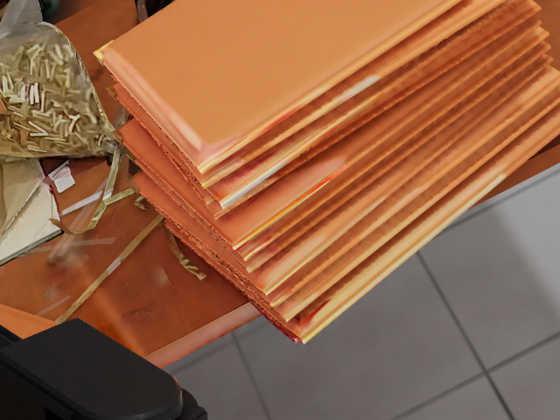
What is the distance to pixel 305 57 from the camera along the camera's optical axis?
179.4 cm

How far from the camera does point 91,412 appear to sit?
1.530 m

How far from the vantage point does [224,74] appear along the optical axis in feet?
5.981

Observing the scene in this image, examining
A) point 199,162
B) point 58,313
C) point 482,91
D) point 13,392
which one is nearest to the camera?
point 13,392

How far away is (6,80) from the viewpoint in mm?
2114

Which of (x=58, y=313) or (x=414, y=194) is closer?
(x=414, y=194)

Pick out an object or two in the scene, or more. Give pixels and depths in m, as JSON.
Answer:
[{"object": "pale yellow strips", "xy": [110, 183], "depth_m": 2.122}, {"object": "small white paper scrap", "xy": [62, 173], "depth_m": 2.172}]

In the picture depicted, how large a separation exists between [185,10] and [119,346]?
420 mm

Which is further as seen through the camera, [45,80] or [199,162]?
[45,80]

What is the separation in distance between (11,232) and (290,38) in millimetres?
453

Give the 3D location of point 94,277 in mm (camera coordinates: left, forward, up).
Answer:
(181, 2042, -66)

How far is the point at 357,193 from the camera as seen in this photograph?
6.086 feet

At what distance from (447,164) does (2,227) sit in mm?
517

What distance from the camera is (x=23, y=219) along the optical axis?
214.3cm

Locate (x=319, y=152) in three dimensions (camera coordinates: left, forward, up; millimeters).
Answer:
(-35, 1821, 50)

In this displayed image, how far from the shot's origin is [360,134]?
1830 mm

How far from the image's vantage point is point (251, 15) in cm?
187.3

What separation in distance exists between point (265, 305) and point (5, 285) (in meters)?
0.328
